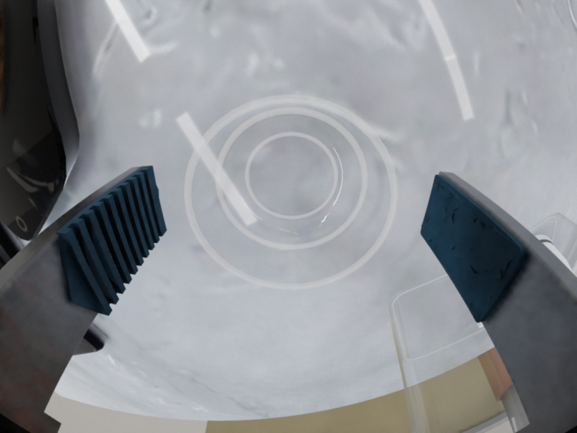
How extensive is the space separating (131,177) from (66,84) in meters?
0.111

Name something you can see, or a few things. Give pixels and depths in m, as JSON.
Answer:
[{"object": "small clear glass", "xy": [263, 164], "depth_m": 0.122}]

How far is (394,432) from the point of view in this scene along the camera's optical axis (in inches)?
45.69

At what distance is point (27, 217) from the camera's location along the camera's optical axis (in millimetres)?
109

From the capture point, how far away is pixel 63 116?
91 millimetres

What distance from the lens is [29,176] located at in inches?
3.71

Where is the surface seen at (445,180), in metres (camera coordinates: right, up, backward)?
(0.047, 0.011, -0.066)

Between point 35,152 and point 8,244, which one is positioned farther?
point 8,244

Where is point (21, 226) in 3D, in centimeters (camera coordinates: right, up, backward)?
(-19.5, -0.7, -11.3)

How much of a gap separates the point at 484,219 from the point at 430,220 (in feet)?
0.085

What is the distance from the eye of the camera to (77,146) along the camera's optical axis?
111mm

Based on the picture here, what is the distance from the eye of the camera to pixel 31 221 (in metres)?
0.110

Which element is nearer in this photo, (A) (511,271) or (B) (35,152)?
(A) (511,271)

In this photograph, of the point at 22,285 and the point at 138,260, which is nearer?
the point at 22,285

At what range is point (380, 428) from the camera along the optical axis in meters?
1.240

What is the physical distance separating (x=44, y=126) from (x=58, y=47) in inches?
2.11

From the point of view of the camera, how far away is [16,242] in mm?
153

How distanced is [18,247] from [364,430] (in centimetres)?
200.3
